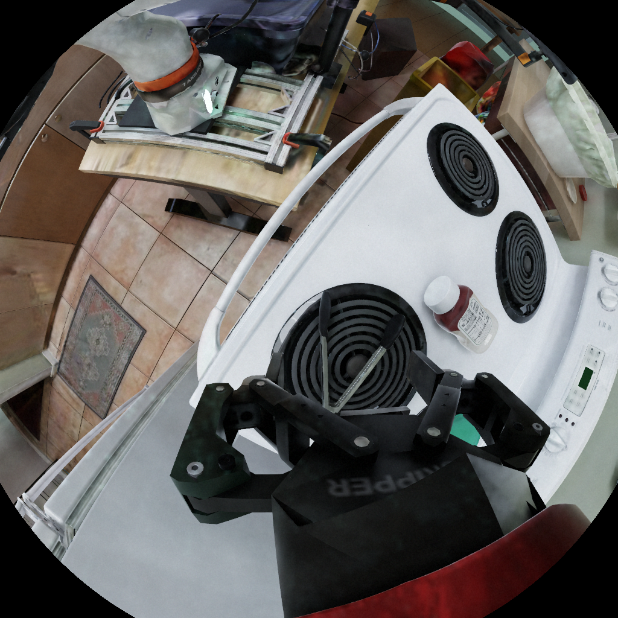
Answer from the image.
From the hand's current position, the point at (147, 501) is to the left.
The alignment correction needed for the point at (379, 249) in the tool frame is 7.7 centimeters to the right and 7.7 centimeters up.
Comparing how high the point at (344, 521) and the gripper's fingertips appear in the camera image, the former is lower.
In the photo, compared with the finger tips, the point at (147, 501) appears lower.
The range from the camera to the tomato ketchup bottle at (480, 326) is 31.4 centimeters.
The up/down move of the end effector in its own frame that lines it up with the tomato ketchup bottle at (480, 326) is 2.8 centimeters down.
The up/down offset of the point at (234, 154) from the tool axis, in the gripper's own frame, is 27.1 centimeters up.
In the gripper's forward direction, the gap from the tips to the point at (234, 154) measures 29.8 centimeters.
